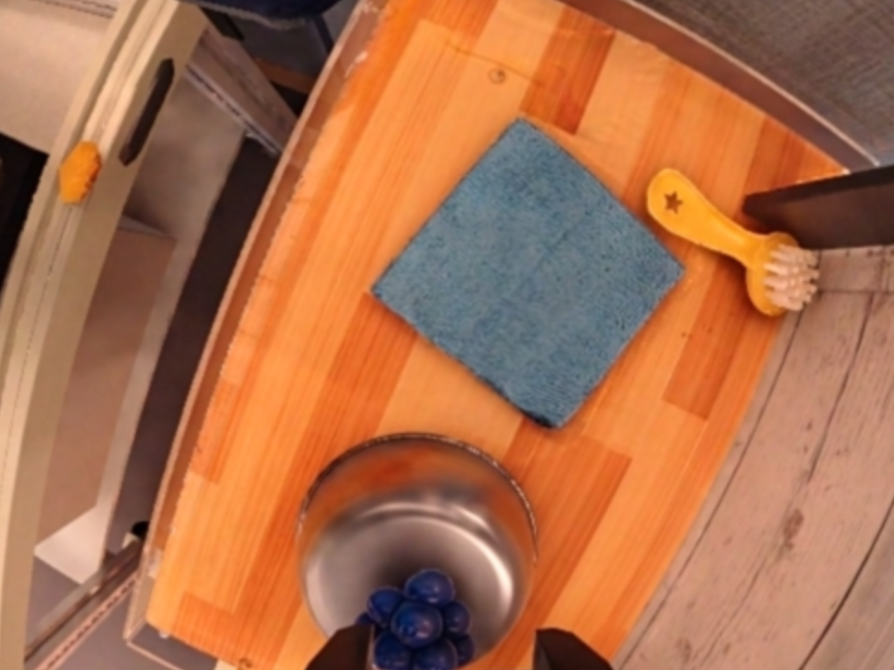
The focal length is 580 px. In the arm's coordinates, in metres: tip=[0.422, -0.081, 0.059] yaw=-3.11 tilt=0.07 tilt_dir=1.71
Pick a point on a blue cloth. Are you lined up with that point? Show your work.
Blue cloth: pixel (522, 301)
Where the gripper would land: (450, 606)
Gap right in the picture ≈ 0.034 m
Gap up in the picture ≈ 0.109 m
Picture right, in the arm's axes = (cos(yaw), sin(yaw)) = (cos(-3.11), sin(-3.11)) = (-1.000, -0.032)
Picture up, in the arm's axes = (-sin(yaw), cos(yaw)) = (0.032, -1.000)
Move = gap right * picture right + gap up * picture up = 0.034 * (-1.000, -0.032) + 0.109 * (0.032, -1.000) = (-0.031, -0.110) m
New position = tip + move = (0.422, -0.081) + (-0.031, -0.110) = (0.391, -0.191) m
Length of the move = sqrt((-0.031)^2 + (-0.110)^2) = 0.114 m
Lined up (within 0.02 m)? 0.114 >= 0.02, so no
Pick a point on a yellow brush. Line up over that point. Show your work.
Yellow brush: pixel (698, 224)
Where the gripper would land: (450, 606)
Gap right in the picture ≈ 0.124 m
Gap up in the picture ≈ 0.146 m
Picture right, in the arm's axes = (cos(yaw), sin(yaw)) = (cos(-3.11), sin(-3.11)) = (-1.000, -0.032)
Picture up, in the arm's axes = (-sin(yaw), cos(yaw)) = (0.032, -1.000)
Move = gap right * picture right + gap up * picture up = 0.124 * (-1.000, -0.032) + 0.146 * (0.032, -1.000) = (-0.119, -0.150) m
New position = tip + move = (0.422, -0.081) + (-0.119, -0.150) = (0.303, -0.231) m
Length of the move = sqrt((-0.119)^2 + (-0.150)^2) = 0.191 m
Already lined up (within 0.02 m)? 0.191 >= 0.02, so no
